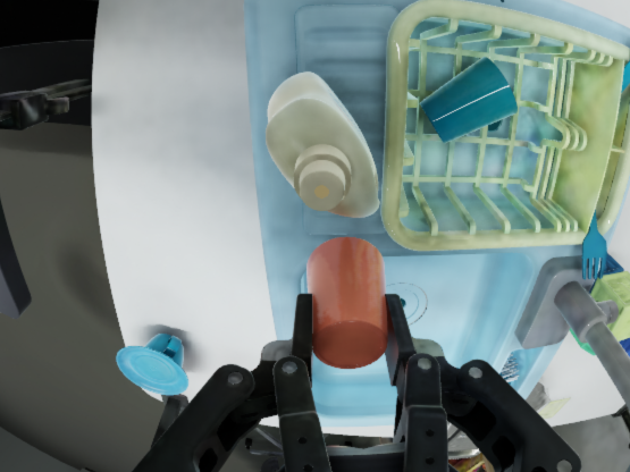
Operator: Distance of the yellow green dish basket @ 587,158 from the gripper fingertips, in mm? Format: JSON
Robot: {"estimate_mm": 193}
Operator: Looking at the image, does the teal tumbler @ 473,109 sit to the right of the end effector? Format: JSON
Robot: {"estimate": true}
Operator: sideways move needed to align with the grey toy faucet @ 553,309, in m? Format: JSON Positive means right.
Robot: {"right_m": 0.166}
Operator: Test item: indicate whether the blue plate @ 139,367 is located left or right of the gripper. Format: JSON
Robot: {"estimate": "left"}
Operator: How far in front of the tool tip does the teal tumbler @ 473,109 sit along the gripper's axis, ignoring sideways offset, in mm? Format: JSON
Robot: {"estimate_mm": 70}
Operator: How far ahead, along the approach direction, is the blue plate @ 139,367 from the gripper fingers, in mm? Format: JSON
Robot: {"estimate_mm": 116}
